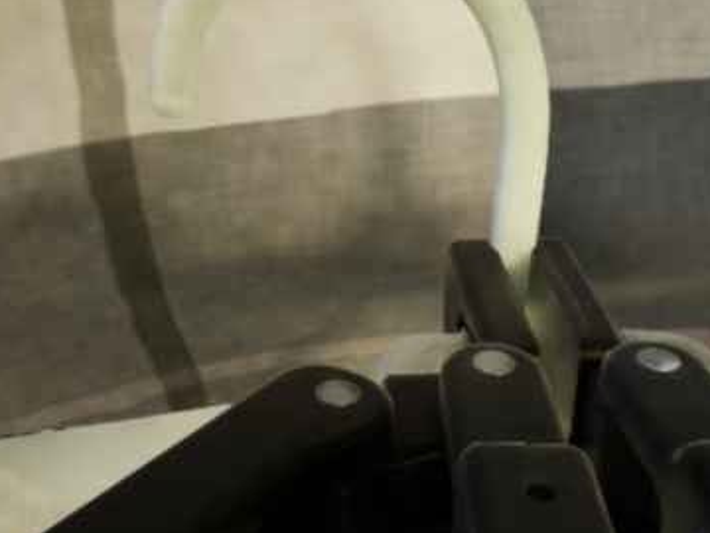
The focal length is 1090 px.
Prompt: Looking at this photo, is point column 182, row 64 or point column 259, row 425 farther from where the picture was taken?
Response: point column 182, row 64

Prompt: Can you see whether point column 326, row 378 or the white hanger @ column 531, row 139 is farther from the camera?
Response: the white hanger @ column 531, row 139

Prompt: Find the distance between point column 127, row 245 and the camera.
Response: 206 mm

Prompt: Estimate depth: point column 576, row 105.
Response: 203 mm

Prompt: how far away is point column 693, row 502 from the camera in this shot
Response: 101 mm

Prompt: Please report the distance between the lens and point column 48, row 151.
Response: 193 mm

